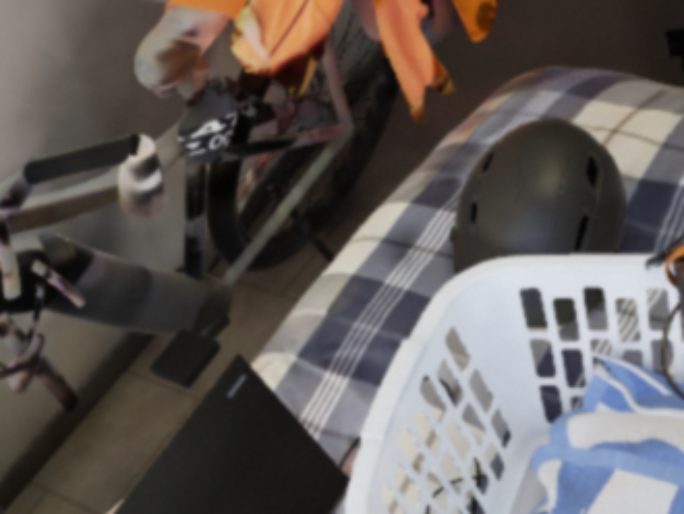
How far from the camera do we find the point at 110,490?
233.9 centimetres

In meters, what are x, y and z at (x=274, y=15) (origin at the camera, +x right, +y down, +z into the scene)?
(-0.104, -0.376, 1.854)

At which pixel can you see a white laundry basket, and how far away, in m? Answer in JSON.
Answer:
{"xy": [504, 361], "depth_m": 1.324}

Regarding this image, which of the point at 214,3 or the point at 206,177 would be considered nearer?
the point at 214,3

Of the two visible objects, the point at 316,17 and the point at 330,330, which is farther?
the point at 316,17

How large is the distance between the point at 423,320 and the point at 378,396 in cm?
10.6

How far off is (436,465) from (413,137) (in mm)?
1716

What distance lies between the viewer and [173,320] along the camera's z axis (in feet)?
7.104

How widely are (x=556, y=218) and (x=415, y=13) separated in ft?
2.489

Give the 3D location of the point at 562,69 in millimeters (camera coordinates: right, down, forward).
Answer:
(364, -309, 1938)

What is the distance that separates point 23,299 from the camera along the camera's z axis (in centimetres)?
175.8

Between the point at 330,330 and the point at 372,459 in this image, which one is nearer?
the point at 372,459

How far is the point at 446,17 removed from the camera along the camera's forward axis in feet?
7.461

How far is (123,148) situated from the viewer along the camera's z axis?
1392mm

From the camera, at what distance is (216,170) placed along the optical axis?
2157 mm

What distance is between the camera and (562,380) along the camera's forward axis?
4.372 feet

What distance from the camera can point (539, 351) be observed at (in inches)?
57.95

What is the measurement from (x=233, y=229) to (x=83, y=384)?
0.497 meters
